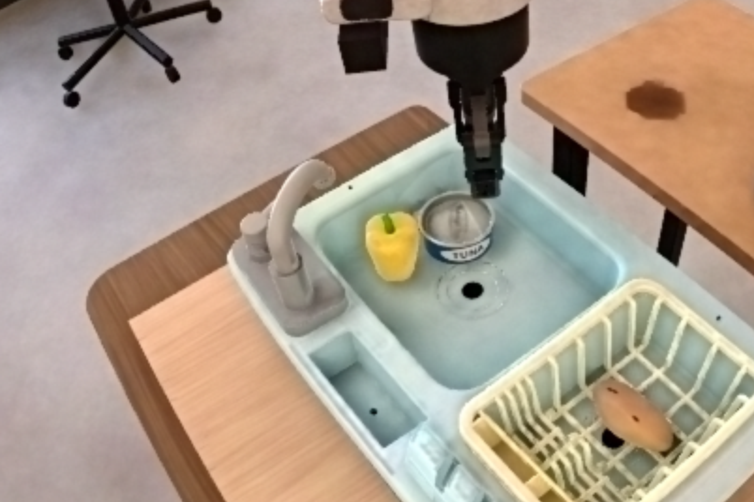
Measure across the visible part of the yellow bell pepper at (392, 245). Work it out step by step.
Physical span ≈ 5.6 cm
Edges: (392, 213), (392, 280)
Span in pixels = 280 - 213 = 67 px
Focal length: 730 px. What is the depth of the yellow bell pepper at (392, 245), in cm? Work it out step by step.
Distance from the camera = focal length · physical span / span in pixels = 730 · 5.6 / 67 = 61.0 cm
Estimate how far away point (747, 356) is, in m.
0.449
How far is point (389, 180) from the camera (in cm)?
62.2
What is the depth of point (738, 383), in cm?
45.2
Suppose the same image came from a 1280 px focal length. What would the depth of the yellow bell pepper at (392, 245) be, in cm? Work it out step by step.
Distance from the camera = focal length · physical span / span in pixels = 1280 · 5.6 / 67 = 107.0 cm
